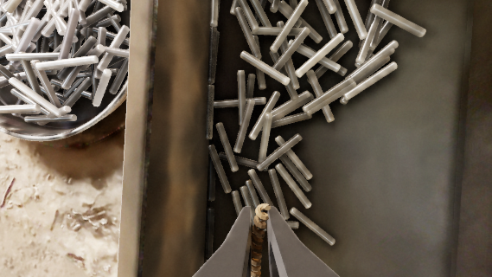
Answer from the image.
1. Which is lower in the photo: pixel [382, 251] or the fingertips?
pixel [382, 251]
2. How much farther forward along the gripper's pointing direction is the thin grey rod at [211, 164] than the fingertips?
~14.0 cm
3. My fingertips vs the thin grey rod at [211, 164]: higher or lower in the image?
lower
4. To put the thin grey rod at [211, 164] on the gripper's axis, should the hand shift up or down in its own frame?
down
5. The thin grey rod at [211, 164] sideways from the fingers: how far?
4.6 cm left
